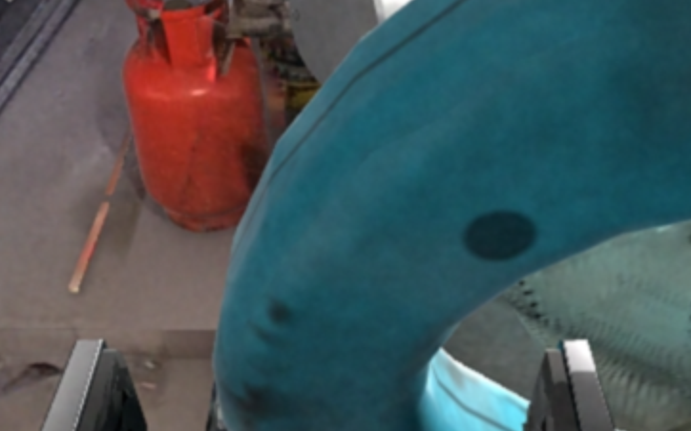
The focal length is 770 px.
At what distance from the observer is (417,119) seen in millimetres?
82

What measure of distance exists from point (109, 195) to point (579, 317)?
184.6 centimetres

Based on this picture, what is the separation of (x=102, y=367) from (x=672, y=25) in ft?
0.28

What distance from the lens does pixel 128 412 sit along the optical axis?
115 mm

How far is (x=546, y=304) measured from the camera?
200 millimetres

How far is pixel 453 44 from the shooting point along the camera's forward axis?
0.08m

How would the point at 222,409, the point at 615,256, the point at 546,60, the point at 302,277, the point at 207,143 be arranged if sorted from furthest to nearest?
the point at 207,143 > the point at 615,256 > the point at 222,409 > the point at 302,277 > the point at 546,60

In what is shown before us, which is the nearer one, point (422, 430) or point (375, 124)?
point (375, 124)

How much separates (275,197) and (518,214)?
3.1 centimetres

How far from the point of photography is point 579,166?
82mm

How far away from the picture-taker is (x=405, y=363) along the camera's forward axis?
10.8 cm

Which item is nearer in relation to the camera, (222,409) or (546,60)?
(546,60)

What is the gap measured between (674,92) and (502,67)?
0.02 meters

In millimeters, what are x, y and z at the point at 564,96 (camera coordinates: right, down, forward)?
(22, -12, 76)

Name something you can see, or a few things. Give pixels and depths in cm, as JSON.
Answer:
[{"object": "gas cylinder", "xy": [218, 123], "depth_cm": 159.7}]

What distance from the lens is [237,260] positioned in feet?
0.36

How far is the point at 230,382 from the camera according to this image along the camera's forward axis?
0.12 meters

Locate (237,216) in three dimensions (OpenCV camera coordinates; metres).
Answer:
(-0.253, 0.002, 1.838)
